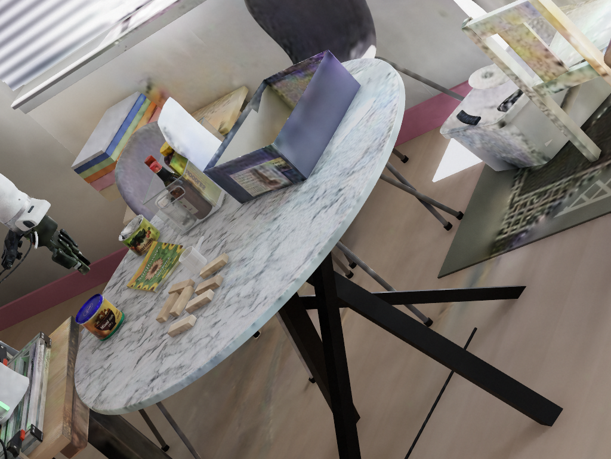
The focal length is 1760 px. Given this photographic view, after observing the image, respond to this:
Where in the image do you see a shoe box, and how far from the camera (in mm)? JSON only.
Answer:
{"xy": [272, 125], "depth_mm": 4209}

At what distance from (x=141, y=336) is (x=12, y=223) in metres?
0.413

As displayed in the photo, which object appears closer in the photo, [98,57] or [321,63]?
[321,63]

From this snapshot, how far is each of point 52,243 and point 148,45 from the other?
1.813m

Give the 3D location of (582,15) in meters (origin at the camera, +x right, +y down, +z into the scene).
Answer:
(0.724, -0.560, 4.621)

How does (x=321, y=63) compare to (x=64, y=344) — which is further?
(x=64, y=344)

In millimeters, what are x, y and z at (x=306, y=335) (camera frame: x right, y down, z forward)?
(2, 250, 4157)

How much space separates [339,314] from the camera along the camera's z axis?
4.086m

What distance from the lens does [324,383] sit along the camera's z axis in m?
4.362

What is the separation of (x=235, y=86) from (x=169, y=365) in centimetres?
219.7

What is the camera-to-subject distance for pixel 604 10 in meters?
4.538

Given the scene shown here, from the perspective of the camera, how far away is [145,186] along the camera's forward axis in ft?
15.856

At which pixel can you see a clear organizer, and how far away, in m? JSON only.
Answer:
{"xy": [201, 203], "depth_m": 4.191}

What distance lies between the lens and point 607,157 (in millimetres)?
4610

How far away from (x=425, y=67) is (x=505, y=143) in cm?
65.5

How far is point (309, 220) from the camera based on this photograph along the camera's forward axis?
12.248ft

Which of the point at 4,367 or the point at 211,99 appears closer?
the point at 4,367

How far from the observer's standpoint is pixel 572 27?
14.211ft

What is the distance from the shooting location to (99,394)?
12.955ft
